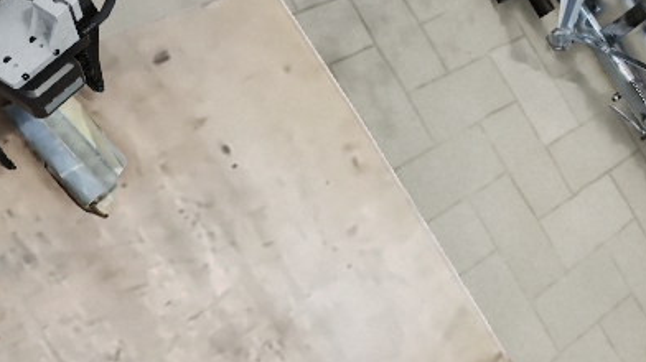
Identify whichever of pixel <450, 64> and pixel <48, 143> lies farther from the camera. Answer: Probably pixel <450, 64>.
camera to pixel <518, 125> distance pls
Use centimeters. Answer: 133.7 centimetres or so.
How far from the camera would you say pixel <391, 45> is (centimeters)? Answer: 128.6 centimetres, roughly.
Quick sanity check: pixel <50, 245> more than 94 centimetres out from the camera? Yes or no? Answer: No
